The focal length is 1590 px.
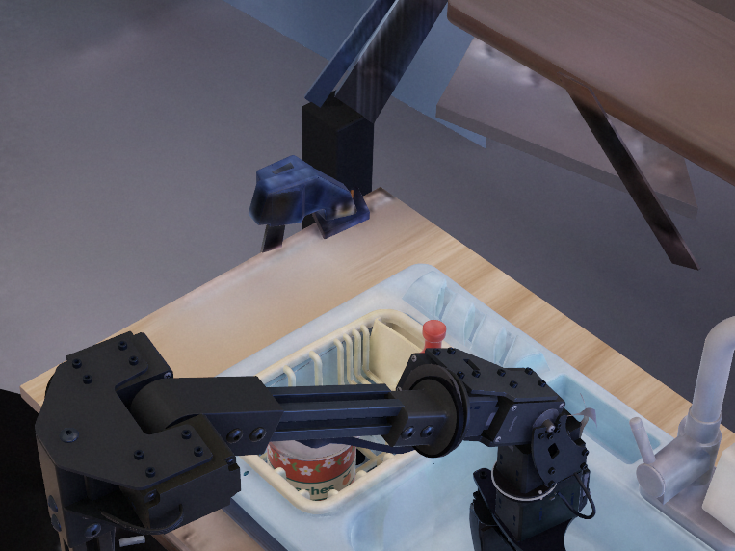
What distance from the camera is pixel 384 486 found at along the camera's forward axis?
1.090m

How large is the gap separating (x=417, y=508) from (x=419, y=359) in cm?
25.4

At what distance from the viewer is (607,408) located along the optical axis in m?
1.157

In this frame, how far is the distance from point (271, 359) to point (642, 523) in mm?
296

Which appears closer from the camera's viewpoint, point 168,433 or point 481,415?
point 168,433

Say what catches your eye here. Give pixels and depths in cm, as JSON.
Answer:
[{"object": "gray faucet spout", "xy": [710, 400], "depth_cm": 103.2}, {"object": "blue clamp", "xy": [296, 182], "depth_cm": 136.1}, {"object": "yellow dish rack", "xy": [395, 334], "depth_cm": 119.6}, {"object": "gray faucet knob", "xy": [643, 473], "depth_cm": 104.4}]

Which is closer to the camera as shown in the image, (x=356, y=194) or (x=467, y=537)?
(x=467, y=537)

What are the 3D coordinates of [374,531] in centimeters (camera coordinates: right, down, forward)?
(0.5, 17.6, 109.4)

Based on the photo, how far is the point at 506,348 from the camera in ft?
3.912

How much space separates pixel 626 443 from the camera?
3.795 feet

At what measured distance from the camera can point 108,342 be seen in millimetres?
778

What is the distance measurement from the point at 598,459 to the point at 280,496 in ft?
0.736

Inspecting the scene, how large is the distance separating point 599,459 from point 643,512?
51 millimetres

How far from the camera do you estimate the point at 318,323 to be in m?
1.212

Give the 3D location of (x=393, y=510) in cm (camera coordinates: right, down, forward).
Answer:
(1.8, 16.2, 110.0)

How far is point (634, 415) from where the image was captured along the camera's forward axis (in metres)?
1.146

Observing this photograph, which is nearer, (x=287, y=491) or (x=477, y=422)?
(x=477, y=422)

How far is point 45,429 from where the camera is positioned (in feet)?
2.403
